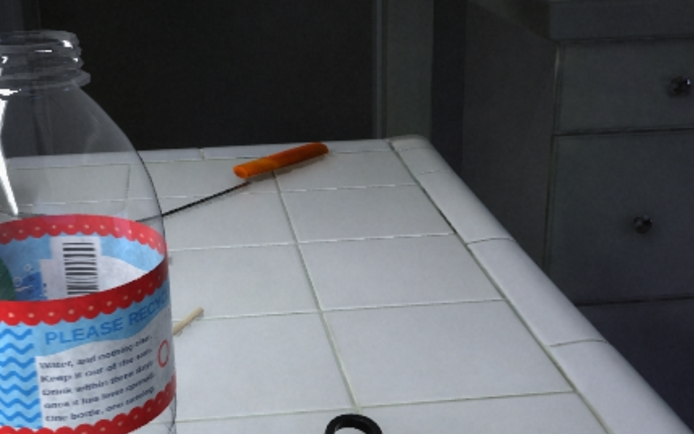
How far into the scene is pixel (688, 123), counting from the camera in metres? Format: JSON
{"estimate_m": 1.85}
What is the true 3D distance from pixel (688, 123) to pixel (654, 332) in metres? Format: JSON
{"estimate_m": 0.37}
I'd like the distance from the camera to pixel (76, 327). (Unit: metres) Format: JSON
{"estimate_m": 0.27}
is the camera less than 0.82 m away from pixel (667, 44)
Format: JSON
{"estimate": false}
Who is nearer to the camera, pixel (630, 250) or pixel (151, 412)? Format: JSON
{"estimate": "pixel (151, 412)"}
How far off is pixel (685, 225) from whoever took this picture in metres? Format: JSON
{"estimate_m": 1.91}
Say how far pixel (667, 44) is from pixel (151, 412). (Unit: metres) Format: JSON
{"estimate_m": 1.64}
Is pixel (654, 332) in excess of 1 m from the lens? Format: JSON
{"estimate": true}
